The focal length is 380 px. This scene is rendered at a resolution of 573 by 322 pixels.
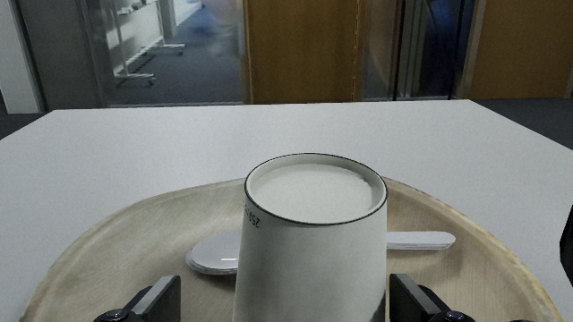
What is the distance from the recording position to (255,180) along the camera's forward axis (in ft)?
0.488

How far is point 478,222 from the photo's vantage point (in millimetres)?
329

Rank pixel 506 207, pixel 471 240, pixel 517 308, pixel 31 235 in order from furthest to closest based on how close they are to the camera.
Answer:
pixel 506 207
pixel 31 235
pixel 471 240
pixel 517 308

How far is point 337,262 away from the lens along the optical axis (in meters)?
0.123

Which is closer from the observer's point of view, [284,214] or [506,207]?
[284,214]

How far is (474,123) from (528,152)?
0.117m

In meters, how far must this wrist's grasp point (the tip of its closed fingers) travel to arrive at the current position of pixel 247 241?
0.046

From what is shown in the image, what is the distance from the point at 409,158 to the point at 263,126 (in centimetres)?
22.1

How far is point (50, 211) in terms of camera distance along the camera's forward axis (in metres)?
0.351

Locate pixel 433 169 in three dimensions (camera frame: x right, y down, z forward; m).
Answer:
(0.164, 0.009, 0.429)

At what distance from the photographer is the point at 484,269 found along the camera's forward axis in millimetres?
221

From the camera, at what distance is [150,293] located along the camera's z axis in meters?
0.135

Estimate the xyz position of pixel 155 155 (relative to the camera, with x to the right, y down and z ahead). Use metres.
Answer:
(-0.162, -0.007, 0.475)

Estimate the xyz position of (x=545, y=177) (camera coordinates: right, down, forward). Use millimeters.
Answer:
(275, 18, 408)

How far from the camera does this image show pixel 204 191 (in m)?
0.295

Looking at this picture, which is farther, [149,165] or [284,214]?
[149,165]

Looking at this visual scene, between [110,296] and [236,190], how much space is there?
0.406ft

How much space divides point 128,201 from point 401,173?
0.283m

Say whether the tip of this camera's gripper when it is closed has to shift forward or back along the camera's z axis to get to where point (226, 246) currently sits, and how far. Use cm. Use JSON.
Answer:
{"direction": "forward", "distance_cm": 8.6}

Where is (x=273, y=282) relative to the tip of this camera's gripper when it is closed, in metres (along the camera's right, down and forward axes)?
(-0.004, -0.015, -0.042)

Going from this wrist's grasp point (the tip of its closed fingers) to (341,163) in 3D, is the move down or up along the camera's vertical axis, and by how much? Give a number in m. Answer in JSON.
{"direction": "up", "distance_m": 0.054}

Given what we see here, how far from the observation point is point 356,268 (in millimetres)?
127

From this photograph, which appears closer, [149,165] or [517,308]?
[517,308]

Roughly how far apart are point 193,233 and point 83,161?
0.264 meters

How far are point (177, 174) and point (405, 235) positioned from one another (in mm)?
266

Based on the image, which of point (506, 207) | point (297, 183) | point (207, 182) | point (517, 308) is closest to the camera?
point (297, 183)

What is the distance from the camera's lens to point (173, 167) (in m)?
0.439
